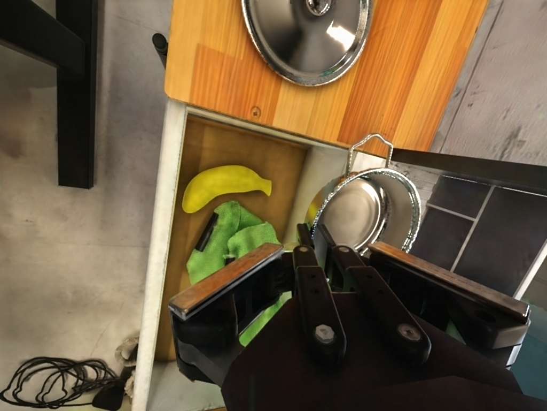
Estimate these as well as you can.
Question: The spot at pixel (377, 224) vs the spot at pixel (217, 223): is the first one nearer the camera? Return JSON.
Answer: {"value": true}

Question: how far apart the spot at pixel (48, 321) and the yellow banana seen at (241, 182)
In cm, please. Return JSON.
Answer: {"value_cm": 90.2}

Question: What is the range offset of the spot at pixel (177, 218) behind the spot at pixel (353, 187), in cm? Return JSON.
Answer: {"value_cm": 6.8}

